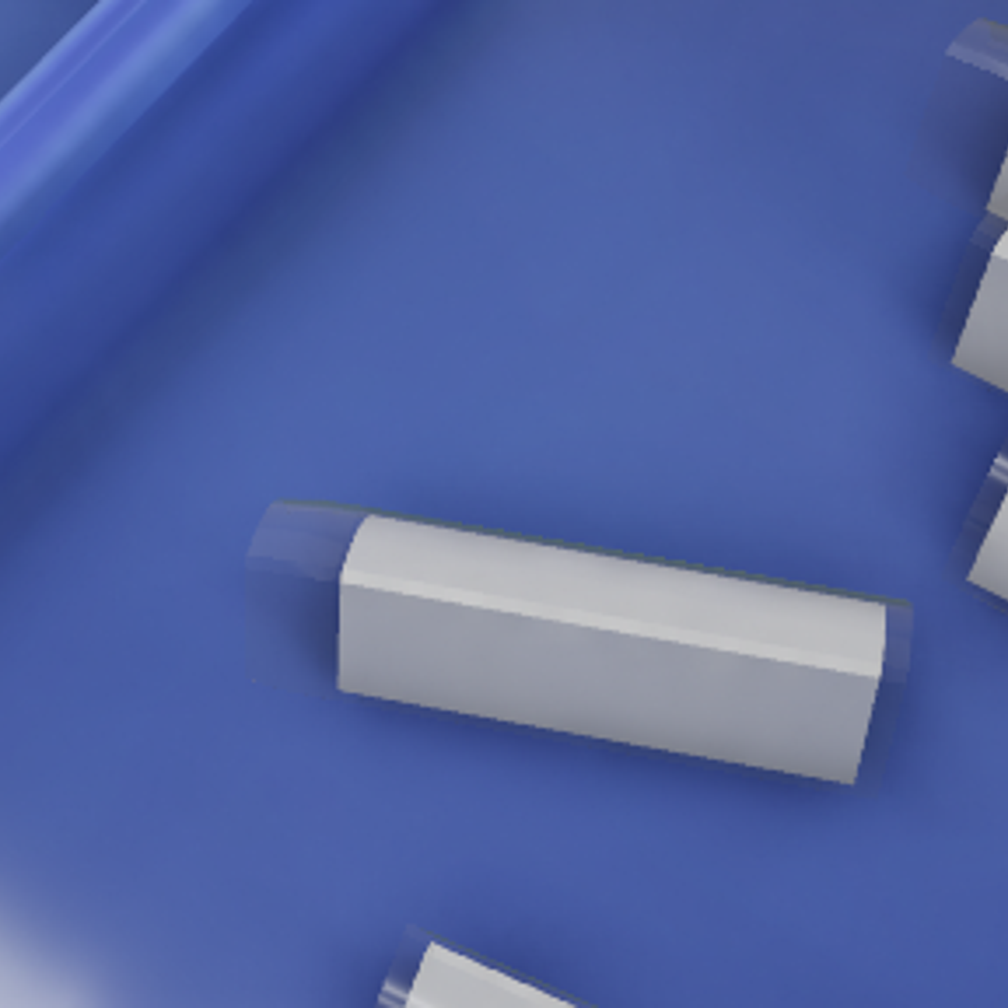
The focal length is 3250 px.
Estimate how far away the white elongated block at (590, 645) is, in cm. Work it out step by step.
True size ~ 6.5 cm
Edge pixels: (245, 582), (902, 702)
Size in the image = sqrt((902 - 245)**2 + (702 - 582)**2) = 668 px
Distance = focal length * true size / size in the image = 3250 * 6.5 / 668 = 31.6 cm
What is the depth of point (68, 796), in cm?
33.4
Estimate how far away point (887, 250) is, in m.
0.35
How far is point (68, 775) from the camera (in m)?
0.34
